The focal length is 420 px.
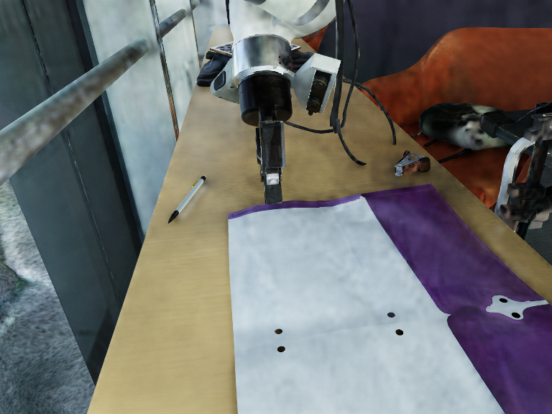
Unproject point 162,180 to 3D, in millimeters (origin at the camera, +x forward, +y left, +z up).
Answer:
(1229, 337, 80)

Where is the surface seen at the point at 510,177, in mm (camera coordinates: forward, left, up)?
(539, -295, 37)

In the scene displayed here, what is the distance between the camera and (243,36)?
22.78 inches

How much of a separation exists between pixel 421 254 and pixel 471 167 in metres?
0.981

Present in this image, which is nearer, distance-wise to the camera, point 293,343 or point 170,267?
point 293,343

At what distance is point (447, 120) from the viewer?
58.07 inches

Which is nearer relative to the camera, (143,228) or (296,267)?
(296,267)

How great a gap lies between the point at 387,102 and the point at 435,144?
0.861 feet

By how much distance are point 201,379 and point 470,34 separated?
1680 millimetres

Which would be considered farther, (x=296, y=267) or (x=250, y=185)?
(x=250, y=185)

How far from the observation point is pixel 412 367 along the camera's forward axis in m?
0.346

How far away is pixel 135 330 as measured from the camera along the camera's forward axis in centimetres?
40.5

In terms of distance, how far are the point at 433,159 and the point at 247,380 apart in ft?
1.679

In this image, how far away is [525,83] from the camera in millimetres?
1465

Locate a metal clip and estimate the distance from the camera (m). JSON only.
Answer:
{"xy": [423, 167], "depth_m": 0.662}

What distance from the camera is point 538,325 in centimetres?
37.4

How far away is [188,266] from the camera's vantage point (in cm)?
49.2

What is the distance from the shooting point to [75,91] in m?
0.571
